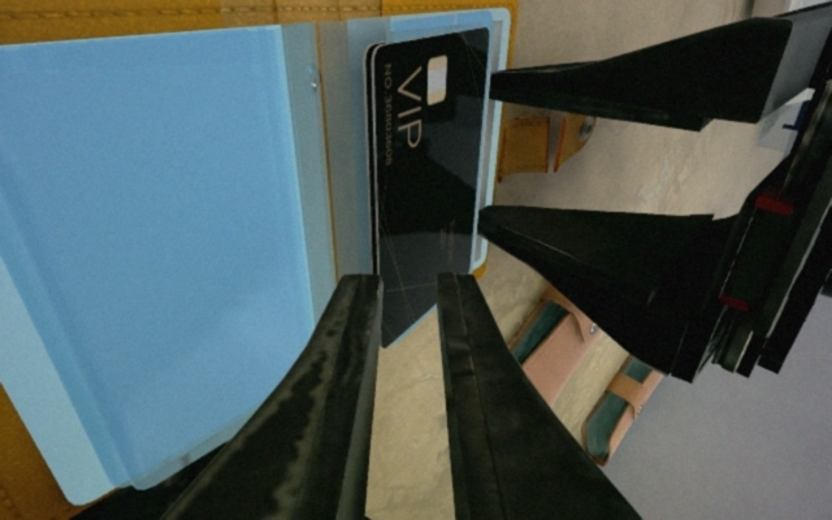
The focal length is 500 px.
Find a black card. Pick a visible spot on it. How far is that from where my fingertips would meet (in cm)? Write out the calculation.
Where the fingertips would meet: at (410, 325), depth ~ 11.2 cm
Black card: at (410, 142), depth ~ 12.8 cm
Ahead = object depth - fingertip depth = 12.8 - 11.2 = 1.6 cm
Right of the fingertips ~ 0.0 cm
Down from the fingertips ~ -4.5 cm
Straight-line distance = sqrt(ahead**2 + right**2 + down**2) = sqrt(1.6**2 + 0.0**2 + (-4.5)**2) = 4.8 cm
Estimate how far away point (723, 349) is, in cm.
14.3
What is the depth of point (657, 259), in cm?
16.1
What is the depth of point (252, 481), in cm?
6.1
